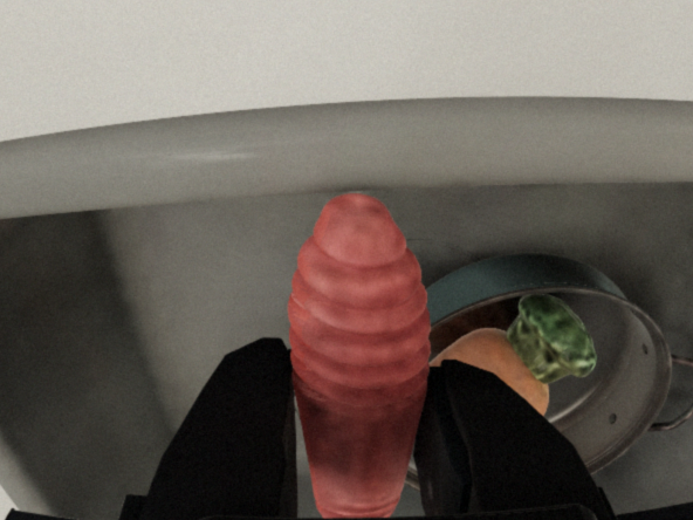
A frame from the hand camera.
(1) How far is the point at [462, 206] from where the picture was taken? [mm]
Solution: 167 millimeters.
(2) How far is the point at [674, 127] from where the picture was taken? [mm]
Solution: 81 millimeters.
(3) How far is the point at [217, 175] from where the picture was taken? [mm]
Solution: 86 millimeters.
(4) How far is the point at [274, 81] from where the picture was taken? [mm]
Solution: 84 millimeters.
(5) How far is the point at [336, 238] from where the picture was taken? [mm]
Solution: 82 millimeters.
(6) How far is the point at [618, 254] from where the picture was taken? [mm]
Solution: 176 millimeters.
